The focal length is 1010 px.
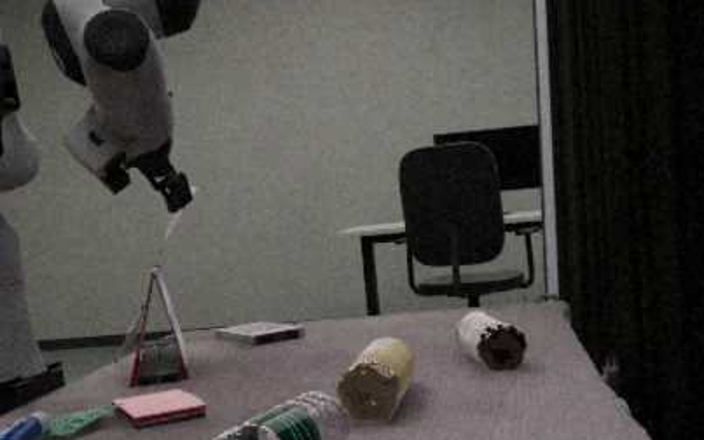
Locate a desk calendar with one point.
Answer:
(131,337)

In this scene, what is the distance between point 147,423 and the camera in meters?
1.07

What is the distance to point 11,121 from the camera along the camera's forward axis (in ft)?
5.08

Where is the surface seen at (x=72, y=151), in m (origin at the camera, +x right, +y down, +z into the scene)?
(-0.329, -0.081, 1.206)

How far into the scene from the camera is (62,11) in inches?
45.05

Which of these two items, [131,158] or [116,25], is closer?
[116,25]

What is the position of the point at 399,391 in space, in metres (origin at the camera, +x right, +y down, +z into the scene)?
(0.046, 0.170, 0.989)

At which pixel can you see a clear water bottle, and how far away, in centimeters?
(283, 439), 76.9 centimeters

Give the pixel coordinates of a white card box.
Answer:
[280,332]

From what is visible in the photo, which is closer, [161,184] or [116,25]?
[116,25]

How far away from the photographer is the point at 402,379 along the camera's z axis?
1.02 m

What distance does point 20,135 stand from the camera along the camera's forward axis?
1561 mm

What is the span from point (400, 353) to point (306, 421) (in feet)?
0.95

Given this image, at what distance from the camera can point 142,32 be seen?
3.614 ft

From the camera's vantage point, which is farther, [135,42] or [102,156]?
[102,156]

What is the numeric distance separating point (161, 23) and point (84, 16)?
0.10 meters

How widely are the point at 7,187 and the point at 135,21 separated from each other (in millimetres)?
575

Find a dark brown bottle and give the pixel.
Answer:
(483, 344)

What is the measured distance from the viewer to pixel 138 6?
116.5 centimetres

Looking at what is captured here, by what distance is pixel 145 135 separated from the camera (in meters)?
1.20

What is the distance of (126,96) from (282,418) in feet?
1.57
